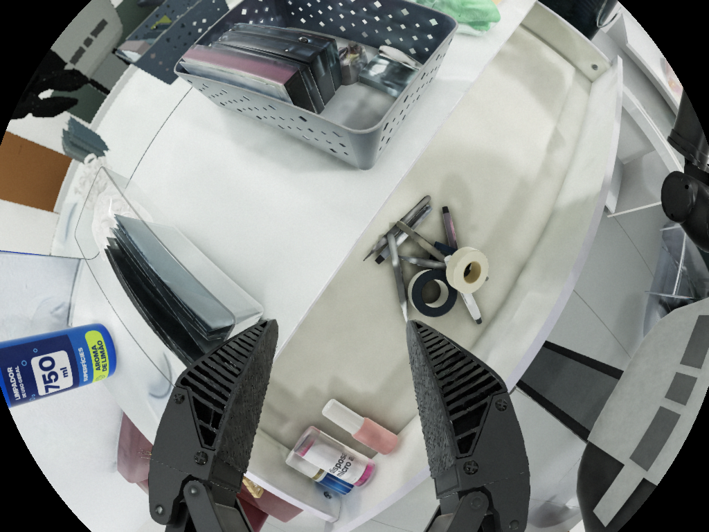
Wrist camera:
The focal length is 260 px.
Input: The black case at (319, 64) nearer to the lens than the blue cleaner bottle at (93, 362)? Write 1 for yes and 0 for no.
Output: 1
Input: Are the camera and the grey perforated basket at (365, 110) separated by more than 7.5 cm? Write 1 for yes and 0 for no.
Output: 1
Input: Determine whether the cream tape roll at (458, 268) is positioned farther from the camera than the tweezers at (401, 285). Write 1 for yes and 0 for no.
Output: 0
